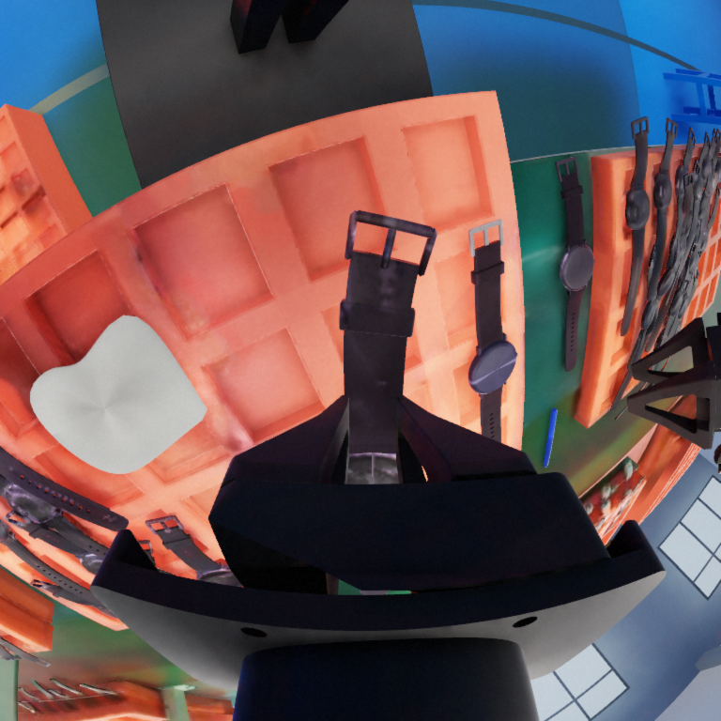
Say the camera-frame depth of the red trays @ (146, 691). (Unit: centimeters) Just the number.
42.3
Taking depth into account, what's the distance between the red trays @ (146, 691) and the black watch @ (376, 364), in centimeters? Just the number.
87.8
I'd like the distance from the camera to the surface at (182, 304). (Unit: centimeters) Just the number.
17.3
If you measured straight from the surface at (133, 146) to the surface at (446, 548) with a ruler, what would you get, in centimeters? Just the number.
70.2
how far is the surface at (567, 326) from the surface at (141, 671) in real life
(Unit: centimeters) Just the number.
87.6
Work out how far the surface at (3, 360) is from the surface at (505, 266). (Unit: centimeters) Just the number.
33.0
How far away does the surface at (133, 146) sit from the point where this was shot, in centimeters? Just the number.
45.8
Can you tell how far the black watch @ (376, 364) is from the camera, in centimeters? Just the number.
12.8
